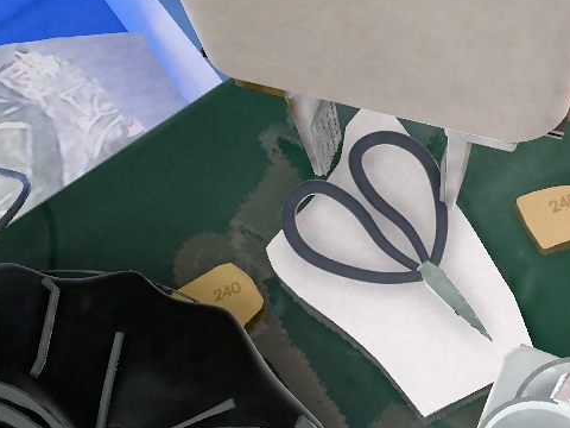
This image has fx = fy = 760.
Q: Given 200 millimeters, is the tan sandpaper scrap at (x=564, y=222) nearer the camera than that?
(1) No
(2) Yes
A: (1) No
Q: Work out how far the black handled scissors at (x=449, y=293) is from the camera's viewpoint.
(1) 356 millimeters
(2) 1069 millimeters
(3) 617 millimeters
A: (1) 356 millimeters
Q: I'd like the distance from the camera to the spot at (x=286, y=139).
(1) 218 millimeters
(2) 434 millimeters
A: (2) 434 millimeters
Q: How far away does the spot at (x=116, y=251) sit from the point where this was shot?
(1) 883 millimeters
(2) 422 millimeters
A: (2) 422 millimeters
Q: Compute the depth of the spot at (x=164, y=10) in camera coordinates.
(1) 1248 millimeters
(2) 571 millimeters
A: (2) 571 millimeters
